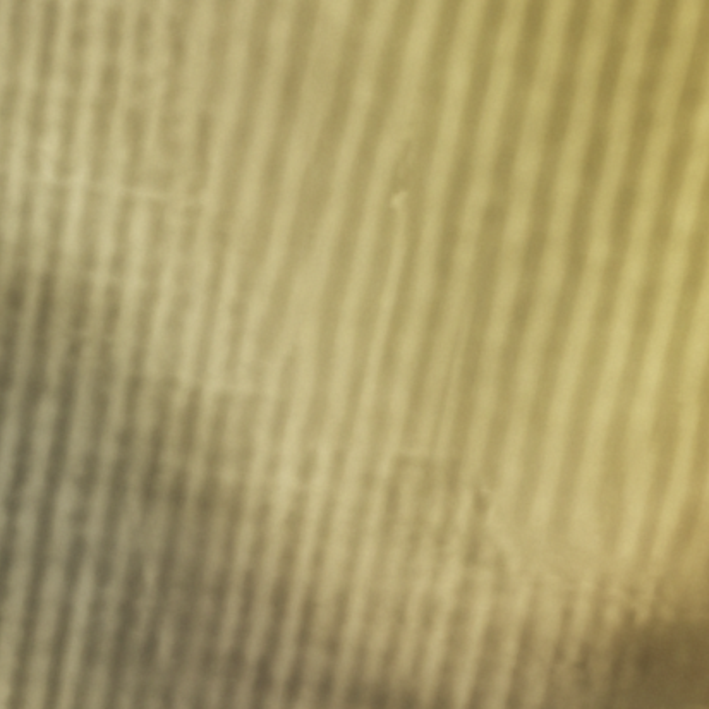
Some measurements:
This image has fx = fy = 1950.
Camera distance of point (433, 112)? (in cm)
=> 31.7 centimeters.
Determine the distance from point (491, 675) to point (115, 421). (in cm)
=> Close to 7.8 centimeters.
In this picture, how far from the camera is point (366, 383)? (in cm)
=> Somewhere near 32.6 centimeters.
